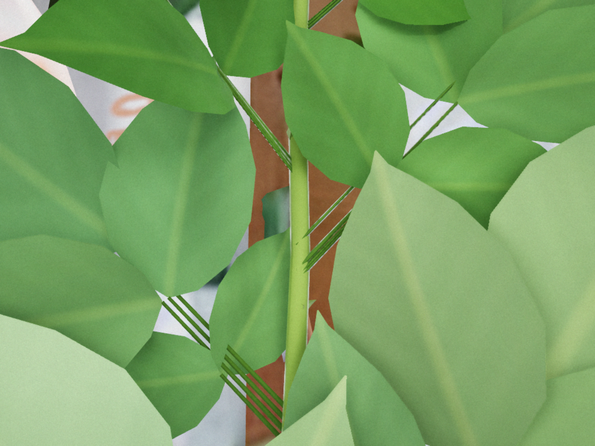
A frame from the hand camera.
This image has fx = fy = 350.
(1) Distance from camera: which is greater, the spot at [12, 335] or the spot at [519, 86]?
Solution: The spot at [519, 86].
(2) Depth reading at the spot at [190, 375] (m)?
Solution: 0.07 meters.
(3) I want to know how far the spot at [519, 86] is from the spot at [225, 352]. In m, please.
Solution: 0.08 meters.
(4) Compare the spot at [219, 425] with the spot at [426, 25]: which one is closer to the camera?
Solution: The spot at [426, 25].
(5) The spot at [225, 352] — depth (m)?
Solution: 0.07 meters.
(6) What distance separates the spot at [160, 208] from the camera (m)?
Solution: 0.06 meters.
